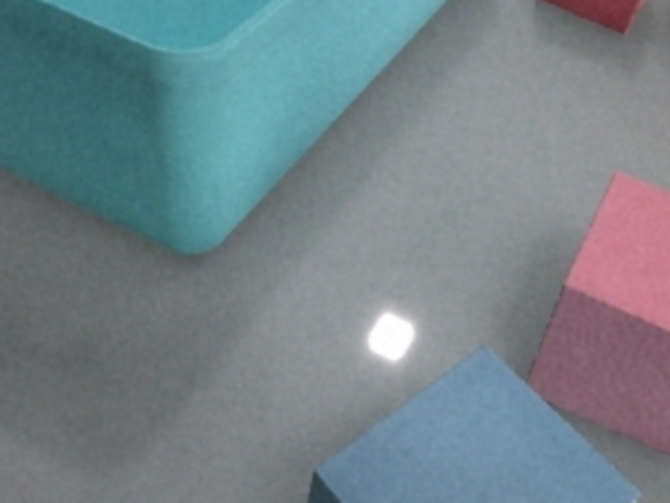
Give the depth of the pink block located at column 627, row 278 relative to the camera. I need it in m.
It's about 0.260 meters away.

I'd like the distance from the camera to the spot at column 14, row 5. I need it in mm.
It's 267 millimeters away.

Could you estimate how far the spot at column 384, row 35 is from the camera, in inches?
Maybe 15.4 inches.

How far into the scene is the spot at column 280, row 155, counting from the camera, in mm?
Estimated at 345 millimeters.

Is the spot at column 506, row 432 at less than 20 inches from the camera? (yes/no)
yes

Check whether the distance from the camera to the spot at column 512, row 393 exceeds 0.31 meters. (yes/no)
no

